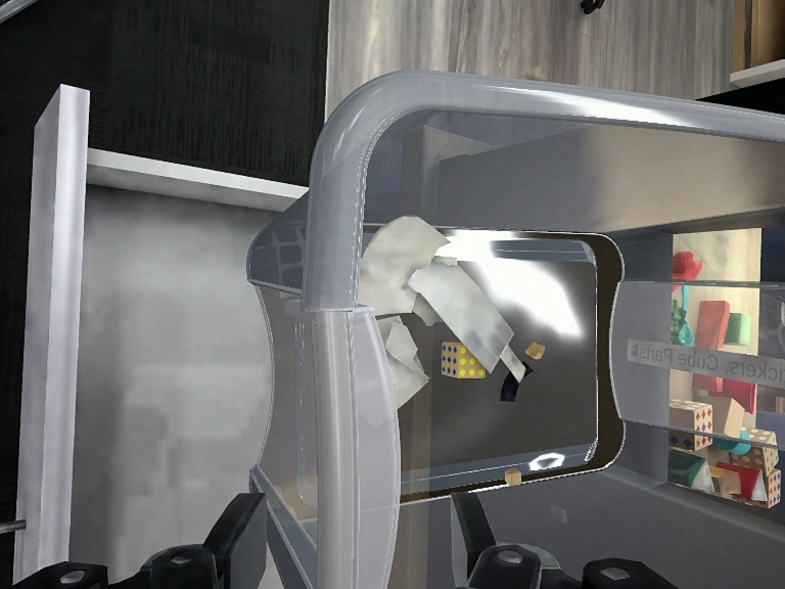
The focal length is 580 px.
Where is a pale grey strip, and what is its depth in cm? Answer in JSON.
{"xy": [459, 291], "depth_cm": 51.4}
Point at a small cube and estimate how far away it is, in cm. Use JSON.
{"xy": [453, 364], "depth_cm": 50.1}
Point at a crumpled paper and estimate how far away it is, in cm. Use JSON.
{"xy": [406, 352], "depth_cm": 50.0}
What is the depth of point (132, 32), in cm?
119.5
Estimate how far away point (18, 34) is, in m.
1.07
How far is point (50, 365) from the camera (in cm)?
40.7
